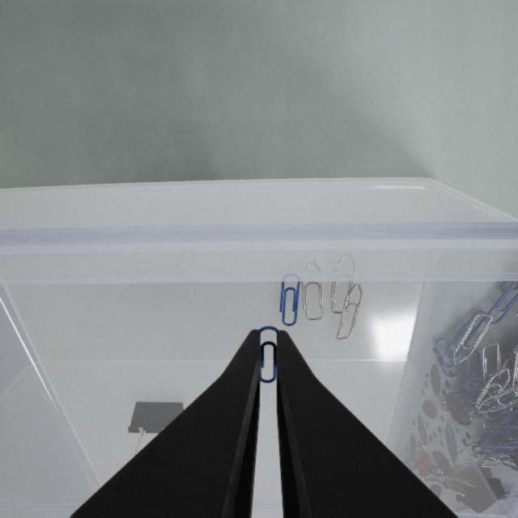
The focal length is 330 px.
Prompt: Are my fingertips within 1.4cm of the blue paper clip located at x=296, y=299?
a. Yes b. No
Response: b

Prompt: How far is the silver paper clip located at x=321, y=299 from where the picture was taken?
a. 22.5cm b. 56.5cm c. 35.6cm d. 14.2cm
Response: d

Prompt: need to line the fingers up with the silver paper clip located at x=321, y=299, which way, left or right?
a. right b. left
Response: a

